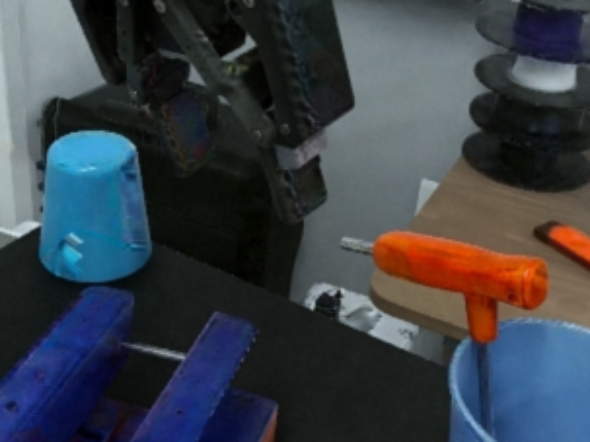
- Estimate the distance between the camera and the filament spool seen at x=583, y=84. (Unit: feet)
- 4.1 ft.
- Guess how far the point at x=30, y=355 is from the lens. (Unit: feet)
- 1.3 ft.
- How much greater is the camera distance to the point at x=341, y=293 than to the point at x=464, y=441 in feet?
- 3.7 ft.
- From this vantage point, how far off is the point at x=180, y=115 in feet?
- 1.3 ft.
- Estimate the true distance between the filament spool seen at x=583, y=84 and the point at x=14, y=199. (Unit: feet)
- 3.5 ft.
